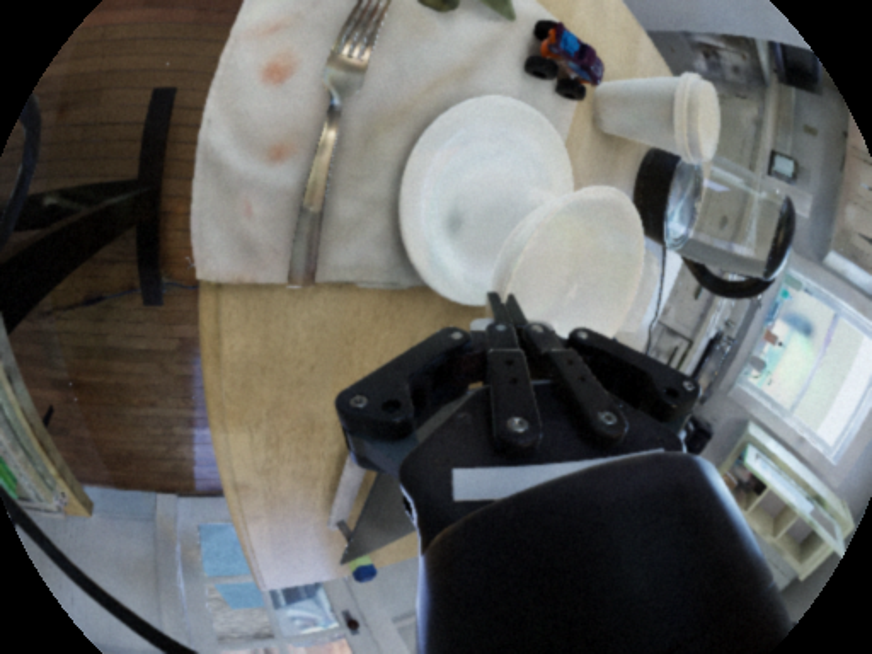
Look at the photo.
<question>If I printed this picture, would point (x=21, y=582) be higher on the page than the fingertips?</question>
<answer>no</answer>
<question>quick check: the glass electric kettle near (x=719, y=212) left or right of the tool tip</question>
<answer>right</answer>
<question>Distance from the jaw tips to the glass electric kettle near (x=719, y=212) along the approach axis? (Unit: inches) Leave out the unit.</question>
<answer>5</answer>
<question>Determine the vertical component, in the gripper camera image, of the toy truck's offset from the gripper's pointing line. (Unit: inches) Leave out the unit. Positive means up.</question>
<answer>+7</answer>
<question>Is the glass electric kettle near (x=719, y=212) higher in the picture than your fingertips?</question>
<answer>yes</answer>
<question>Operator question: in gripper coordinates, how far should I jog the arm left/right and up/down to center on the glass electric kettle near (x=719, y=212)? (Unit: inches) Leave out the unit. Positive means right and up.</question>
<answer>[+11, +3]</answer>
